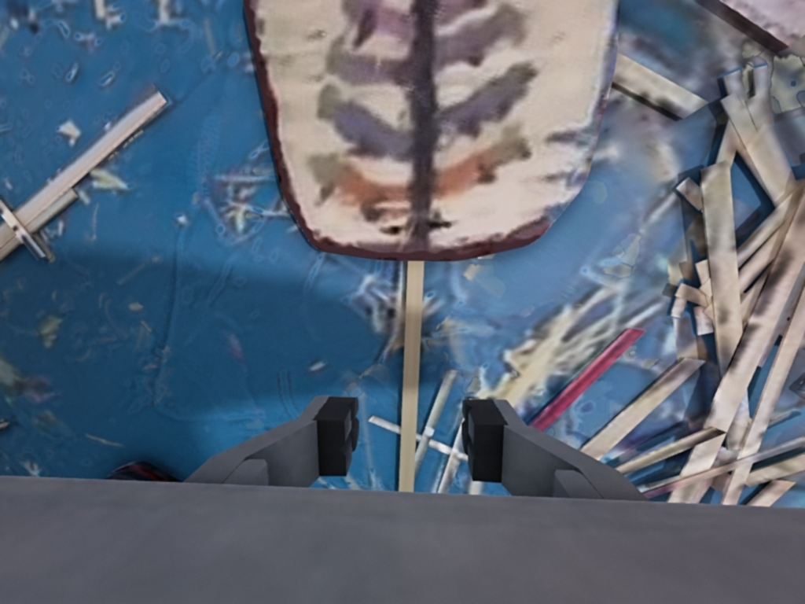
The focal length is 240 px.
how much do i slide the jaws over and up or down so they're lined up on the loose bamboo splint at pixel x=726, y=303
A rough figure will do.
16 cm to the right and 4 cm up
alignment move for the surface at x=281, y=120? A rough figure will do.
6 cm to the left and 13 cm up
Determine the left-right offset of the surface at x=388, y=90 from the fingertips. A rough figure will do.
1 cm to the left
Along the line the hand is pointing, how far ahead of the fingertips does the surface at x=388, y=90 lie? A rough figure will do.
4 cm
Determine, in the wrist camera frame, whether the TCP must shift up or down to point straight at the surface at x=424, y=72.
up
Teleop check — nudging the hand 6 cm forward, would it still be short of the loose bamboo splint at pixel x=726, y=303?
no
